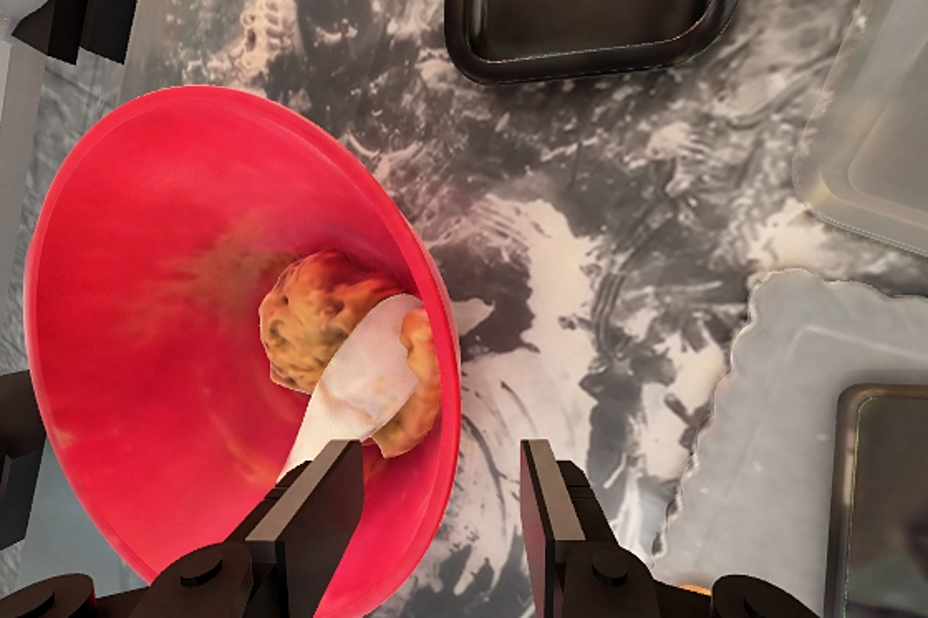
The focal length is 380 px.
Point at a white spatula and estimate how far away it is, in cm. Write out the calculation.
Position in the image: (363, 386)
Edges: (323, 371), (386, 422)
Apparent span = √((386 − 323)² + (422 − 371)²) = 81 px
Actual span ≈ 4.3 cm
Depth = focal length × actual span / apparent span = 380 × 4.3 / 81 = 20.2 cm
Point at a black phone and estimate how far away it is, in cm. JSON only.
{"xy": [910, 569], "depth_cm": 16.8}
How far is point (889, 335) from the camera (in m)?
0.169
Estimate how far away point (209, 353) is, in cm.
26.7
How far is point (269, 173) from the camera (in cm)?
21.5
